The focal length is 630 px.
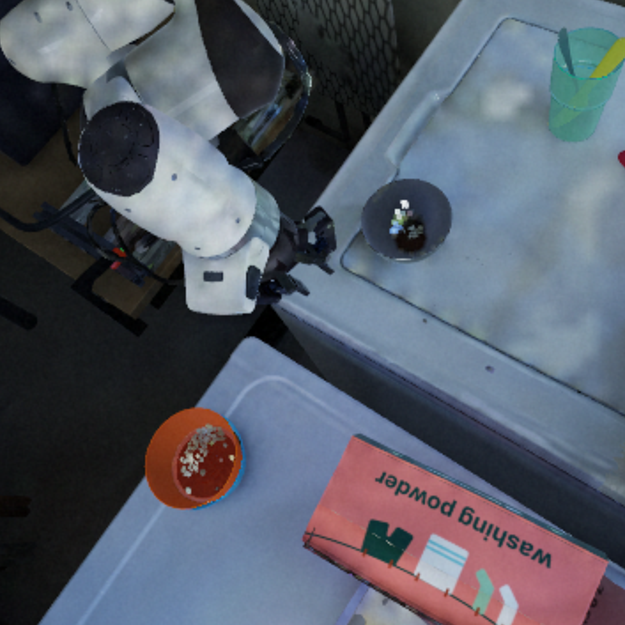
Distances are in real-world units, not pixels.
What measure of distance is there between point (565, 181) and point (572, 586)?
563mm

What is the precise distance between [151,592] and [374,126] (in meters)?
0.710

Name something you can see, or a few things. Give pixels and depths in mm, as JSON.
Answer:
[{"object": "orange bowl", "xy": [156, 461], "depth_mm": 807}, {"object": "washing machine", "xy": [569, 236], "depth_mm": 827}, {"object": "detergent box", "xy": [378, 494], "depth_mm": 539}, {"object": "silver metal bowl", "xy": [404, 211], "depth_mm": 884}]

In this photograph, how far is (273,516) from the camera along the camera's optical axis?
0.792m

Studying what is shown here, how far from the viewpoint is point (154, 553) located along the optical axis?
810 mm

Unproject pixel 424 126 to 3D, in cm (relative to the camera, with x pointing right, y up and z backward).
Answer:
(17.6, 29.2, -96.8)

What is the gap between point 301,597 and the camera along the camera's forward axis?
75.2cm

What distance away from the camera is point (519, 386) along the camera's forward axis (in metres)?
0.779

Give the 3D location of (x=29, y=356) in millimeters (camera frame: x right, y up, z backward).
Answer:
(-881, -133, -2054)

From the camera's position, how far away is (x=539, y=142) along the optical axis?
887mm

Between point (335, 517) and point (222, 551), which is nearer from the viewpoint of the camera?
point (335, 517)

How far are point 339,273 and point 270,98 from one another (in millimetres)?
386

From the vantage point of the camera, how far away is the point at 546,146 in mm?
882

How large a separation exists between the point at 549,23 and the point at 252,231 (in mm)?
711

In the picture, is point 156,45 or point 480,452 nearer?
point 156,45

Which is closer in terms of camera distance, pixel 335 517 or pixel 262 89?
pixel 262 89

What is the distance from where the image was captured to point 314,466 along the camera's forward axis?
2.631ft

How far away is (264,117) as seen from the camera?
1226 millimetres
